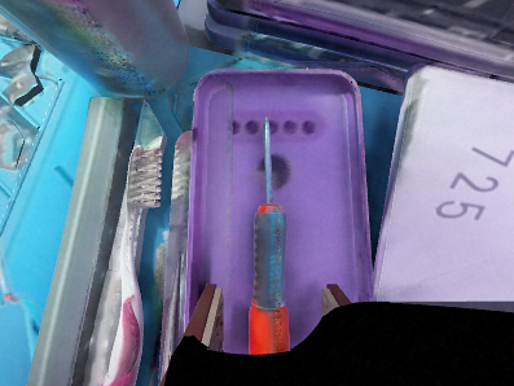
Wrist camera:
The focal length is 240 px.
Where is the surface at [491, 26] left-right relative to the gripper fingers, and how far? Tell me briefly. -> Estimate: 89mm to the right.
Where is the surface at [214, 1] left-right relative to the gripper fingers, and how far? Tell me briefly. -> Estimate: 24mm to the left.
Up or down from the gripper's aim in the wrist cam: how far to the surface at [214, 1]? Tell me briefly. -> Move 125mm up.
Along the approach direction, how far must the gripper still advance to reach the surface at [491, 26]? Tell me briefly. -> The surface at [491, 26]: 23mm.
Which way in the onboard image, up or down, gets the tool pointing at the surface at [491, 26]? Tell me briefly. -> That's a move up.
How far does the arm still need to advance before the fingertips are even with the surface at [214, 1]? Tell me briefly. -> About 37mm along the axis.
